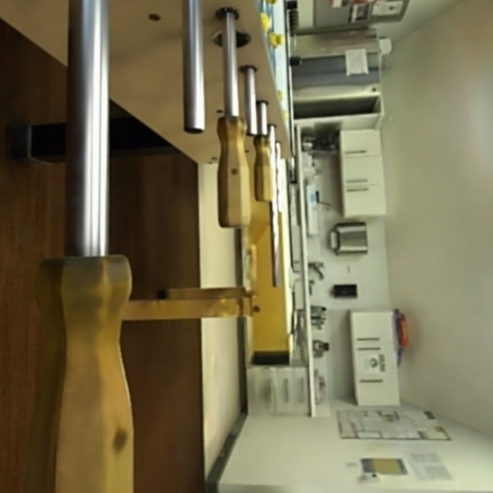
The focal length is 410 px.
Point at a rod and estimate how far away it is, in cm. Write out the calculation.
Position in the image: (264, 156)
Endpoints: (261, 102), (264, 201)
Apparent span = √((264 - 261)² + (201 - 102)²) = 99 px
Actual span ≈ 18.7 cm
Distance = focal length × actual span / apparent span = 410 × 18.7 / 99 = 77.4 cm
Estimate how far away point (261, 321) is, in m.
1.662
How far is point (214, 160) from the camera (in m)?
1.252
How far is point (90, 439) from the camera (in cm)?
13.8
